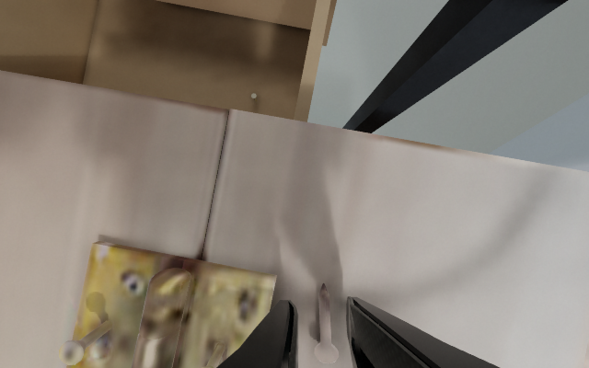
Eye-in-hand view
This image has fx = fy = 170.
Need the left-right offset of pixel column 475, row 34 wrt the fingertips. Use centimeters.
13.5 right
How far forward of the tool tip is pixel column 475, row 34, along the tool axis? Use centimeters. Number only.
7.3
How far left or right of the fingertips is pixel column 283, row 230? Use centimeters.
1.4 left
